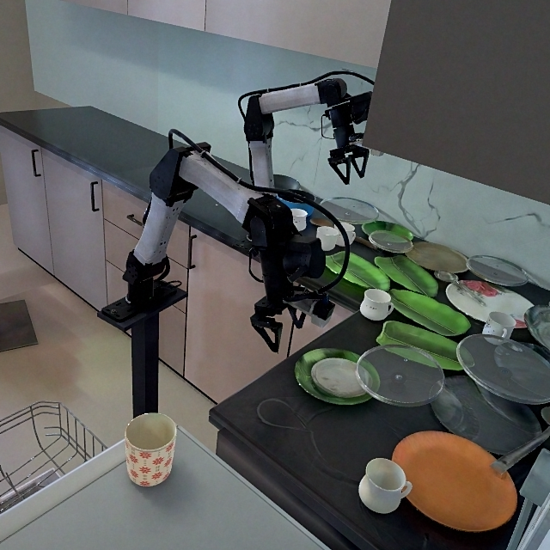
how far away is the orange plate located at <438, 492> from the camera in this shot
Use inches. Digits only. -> 35.0
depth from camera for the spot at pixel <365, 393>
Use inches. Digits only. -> 41.8
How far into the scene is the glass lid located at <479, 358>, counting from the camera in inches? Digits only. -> 46.9
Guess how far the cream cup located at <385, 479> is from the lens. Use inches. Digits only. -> 34.7
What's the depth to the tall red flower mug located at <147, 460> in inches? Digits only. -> 31.4
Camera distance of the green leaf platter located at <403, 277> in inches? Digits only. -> 62.6
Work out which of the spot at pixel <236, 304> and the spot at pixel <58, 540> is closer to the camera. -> spot at pixel <58, 540>
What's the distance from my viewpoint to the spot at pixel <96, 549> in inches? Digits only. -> 29.2
